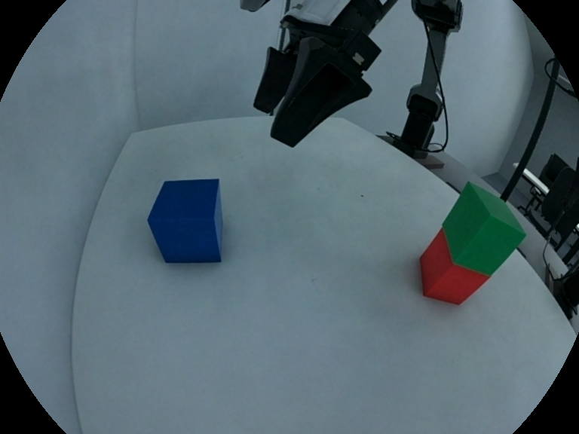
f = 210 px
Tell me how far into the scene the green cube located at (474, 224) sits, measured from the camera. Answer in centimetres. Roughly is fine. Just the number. 12
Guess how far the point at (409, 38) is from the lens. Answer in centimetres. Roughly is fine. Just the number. 70
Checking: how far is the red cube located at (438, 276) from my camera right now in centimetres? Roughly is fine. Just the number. 15
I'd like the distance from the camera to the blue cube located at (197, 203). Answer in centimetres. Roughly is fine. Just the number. 15
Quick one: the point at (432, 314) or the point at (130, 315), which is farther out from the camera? point at (432, 314)
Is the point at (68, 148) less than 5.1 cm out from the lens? no
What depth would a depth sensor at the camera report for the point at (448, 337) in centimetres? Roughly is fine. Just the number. 13
